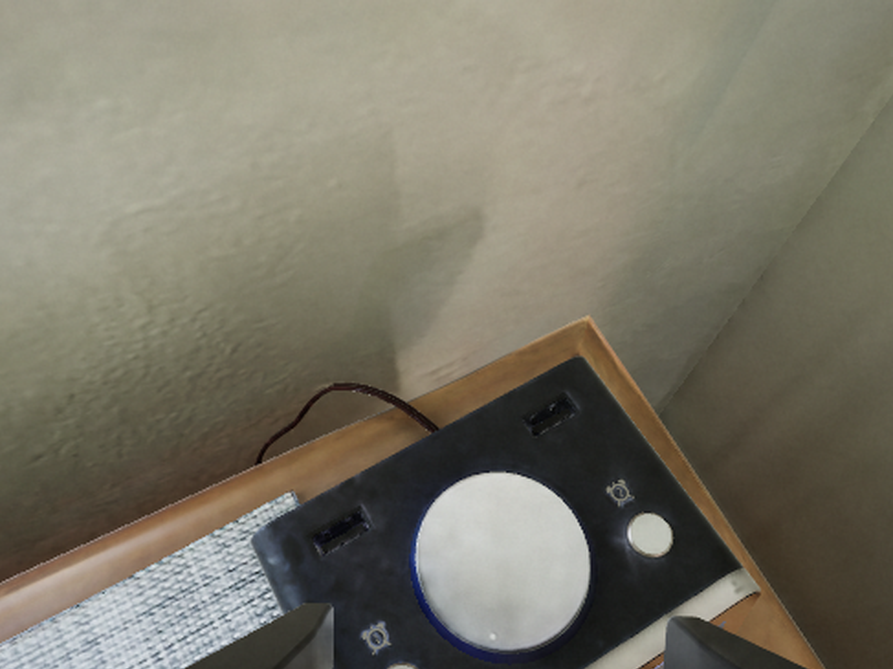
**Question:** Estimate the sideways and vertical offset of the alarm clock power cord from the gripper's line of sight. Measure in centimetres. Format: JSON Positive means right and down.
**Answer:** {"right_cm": -4.7, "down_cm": -1.6}

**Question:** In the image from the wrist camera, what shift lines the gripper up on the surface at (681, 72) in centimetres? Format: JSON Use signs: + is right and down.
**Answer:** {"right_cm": 8.7, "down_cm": -13.8}

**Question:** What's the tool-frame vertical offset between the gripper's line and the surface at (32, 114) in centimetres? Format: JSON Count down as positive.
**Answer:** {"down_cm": -9.6}

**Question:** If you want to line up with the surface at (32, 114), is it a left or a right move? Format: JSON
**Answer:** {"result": "left"}

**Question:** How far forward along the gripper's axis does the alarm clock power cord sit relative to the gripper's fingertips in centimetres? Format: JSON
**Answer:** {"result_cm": 14.9}

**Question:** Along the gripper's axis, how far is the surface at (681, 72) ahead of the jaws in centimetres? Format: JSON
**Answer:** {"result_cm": 20.5}

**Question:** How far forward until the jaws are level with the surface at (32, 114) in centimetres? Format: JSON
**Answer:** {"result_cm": 8.7}

